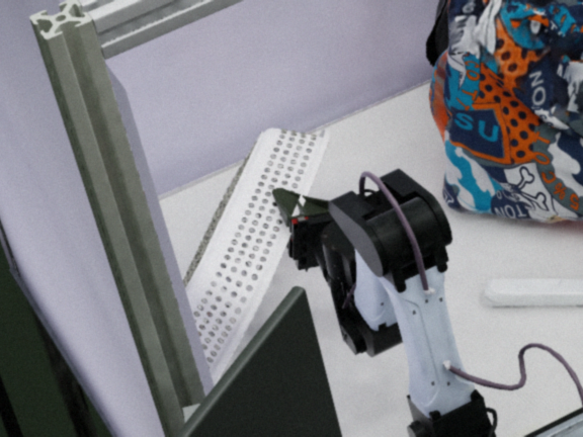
What's the z-distance of the spot at (545, 292) from the camera?
Roughly 9.4 feet.
what is distance of the white plastic basket near (233, 326) to the camera
Roughly 8.9 feet.
What's the extra depth of the spot at (332, 156) beyond the spot at (460, 384)?
Roughly 2.2 feet.
Could you estimate how far the spot at (483, 120) is from the camera?
Roughly 9.4 feet.
How far off is the spot at (369, 294) from whoever took this picture?
Roughly 8.5 feet.
